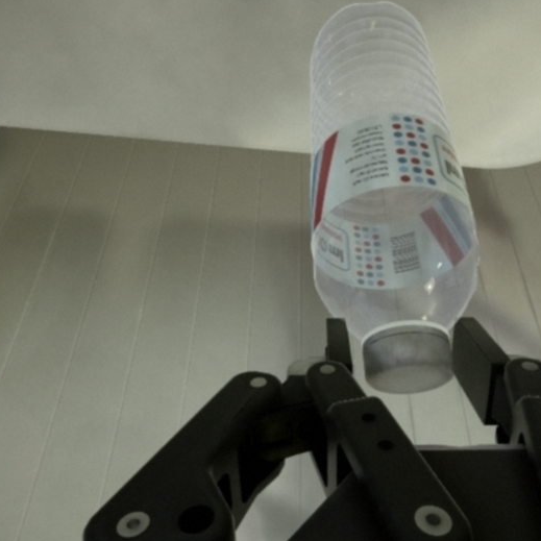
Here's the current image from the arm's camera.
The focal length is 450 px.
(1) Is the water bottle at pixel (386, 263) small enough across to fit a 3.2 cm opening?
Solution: nope
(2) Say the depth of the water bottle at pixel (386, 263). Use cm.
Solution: Somewhere near 14.4 cm.
